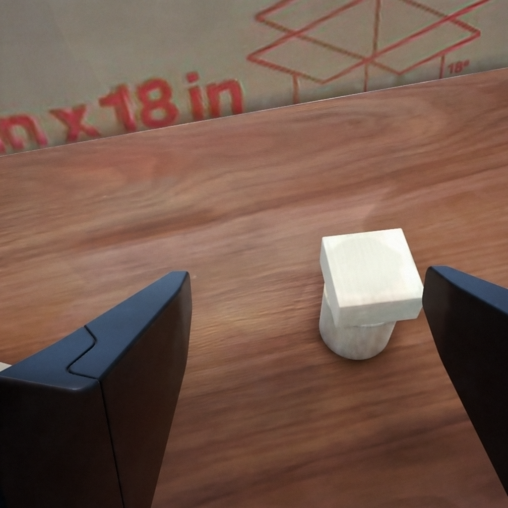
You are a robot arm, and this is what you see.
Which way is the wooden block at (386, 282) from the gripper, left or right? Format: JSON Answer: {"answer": "right"}
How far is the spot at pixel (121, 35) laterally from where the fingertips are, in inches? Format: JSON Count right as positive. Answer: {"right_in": -3.3}
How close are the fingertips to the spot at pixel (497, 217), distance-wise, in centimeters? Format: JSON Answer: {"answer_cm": 16.1}
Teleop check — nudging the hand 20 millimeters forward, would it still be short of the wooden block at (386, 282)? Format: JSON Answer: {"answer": true}
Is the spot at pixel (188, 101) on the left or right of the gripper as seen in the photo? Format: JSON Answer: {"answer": "left"}
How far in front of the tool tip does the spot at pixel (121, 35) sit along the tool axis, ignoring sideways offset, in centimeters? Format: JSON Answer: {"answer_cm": 19.6}
